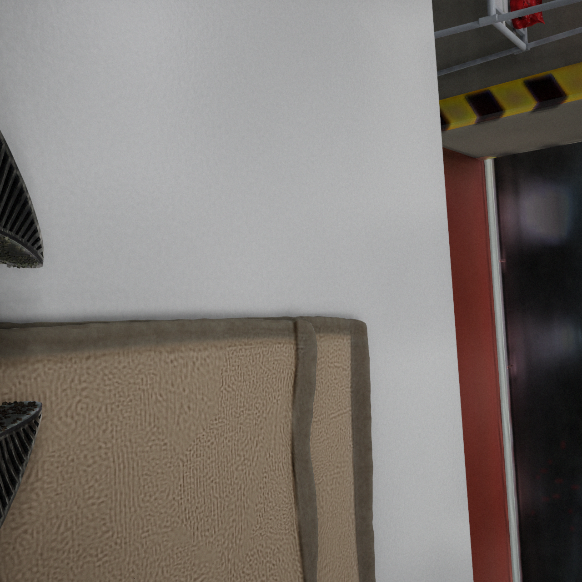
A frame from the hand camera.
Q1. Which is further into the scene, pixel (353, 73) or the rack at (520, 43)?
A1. The rack at (520, 43)

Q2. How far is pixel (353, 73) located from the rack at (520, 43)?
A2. Roughly 161.8 centimeters

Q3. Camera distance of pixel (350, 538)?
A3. Roughly 37.0 centimeters

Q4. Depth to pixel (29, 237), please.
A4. Roughly 17.8 centimeters

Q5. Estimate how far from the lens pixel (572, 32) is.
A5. Roughly 172.7 centimeters

